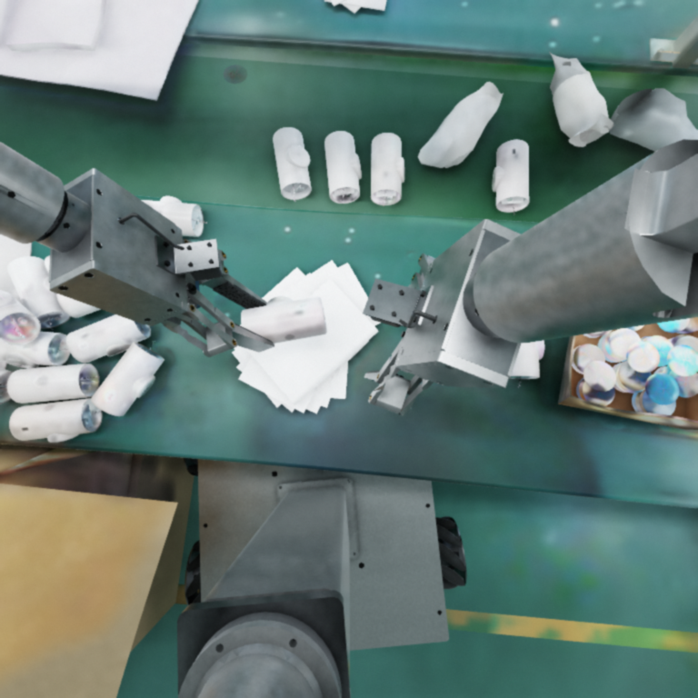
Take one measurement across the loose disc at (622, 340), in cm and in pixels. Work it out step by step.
True size ≈ 4.1 cm
Opposite edges: (613, 352), (632, 330)
Apparent size = √((632 − 613)² + (352 − 330)²) = 29 px
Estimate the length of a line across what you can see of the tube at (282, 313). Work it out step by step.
True size ≈ 5.4 cm
Opposite edges: (279, 296), (287, 341)
Apparent size = √((287 − 279)² + (341 − 296)²) = 46 px
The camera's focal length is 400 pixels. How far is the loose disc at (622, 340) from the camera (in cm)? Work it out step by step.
Distance from the camera = focal length × true size / apparent size = 400 × 4.1 / 29 = 56.6 cm
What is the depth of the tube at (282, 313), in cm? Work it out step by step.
Distance from the camera = focal length × true size / apparent size = 400 × 5.4 / 46 = 47.0 cm
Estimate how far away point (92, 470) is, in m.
0.752
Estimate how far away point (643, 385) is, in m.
0.522
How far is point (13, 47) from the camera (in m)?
0.626
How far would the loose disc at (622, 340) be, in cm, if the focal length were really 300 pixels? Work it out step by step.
Distance from the camera = focal length × true size / apparent size = 300 × 4.1 / 29 = 42.4 cm
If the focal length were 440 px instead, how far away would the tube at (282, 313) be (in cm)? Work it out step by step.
Distance from the camera = focal length × true size / apparent size = 440 × 5.4 / 46 = 51.7 cm
